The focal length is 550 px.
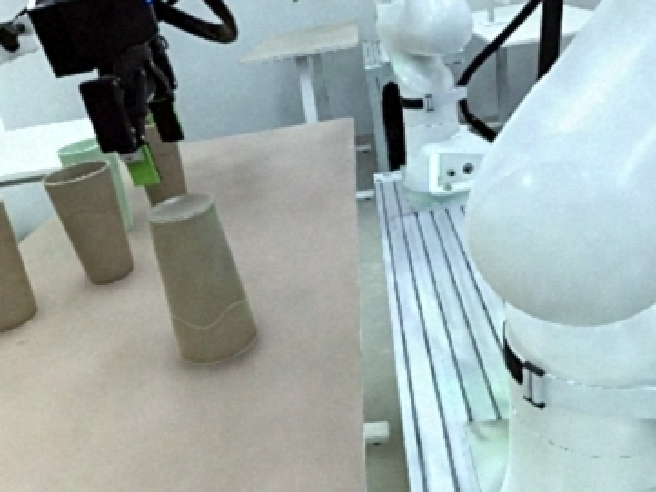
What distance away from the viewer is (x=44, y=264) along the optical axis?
2.808 feet

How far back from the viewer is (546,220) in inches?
9.87

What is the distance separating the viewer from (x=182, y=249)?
0.51 m

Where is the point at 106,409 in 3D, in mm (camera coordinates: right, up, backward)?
(-216, -155, -532)

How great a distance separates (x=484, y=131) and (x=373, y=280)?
1222mm

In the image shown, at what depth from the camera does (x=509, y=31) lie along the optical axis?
1081 millimetres

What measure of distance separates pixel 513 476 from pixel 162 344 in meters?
0.37

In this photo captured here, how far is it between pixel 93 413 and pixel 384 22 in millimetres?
914

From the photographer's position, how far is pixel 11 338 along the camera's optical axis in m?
0.67

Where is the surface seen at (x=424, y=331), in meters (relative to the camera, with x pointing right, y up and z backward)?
(0.132, -0.117, -0.799)

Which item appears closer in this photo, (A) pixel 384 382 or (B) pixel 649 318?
(B) pixel 649 318

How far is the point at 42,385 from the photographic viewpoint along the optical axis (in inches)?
22.80

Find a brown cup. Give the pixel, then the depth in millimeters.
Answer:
[215,278], 534 millimeters

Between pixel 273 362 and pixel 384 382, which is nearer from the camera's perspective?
pixel 273 362

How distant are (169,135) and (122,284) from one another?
29.3cm

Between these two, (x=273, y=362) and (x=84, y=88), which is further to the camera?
(x=273, y=362)

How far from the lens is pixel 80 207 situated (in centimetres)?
69.7

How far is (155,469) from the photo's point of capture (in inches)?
18.07
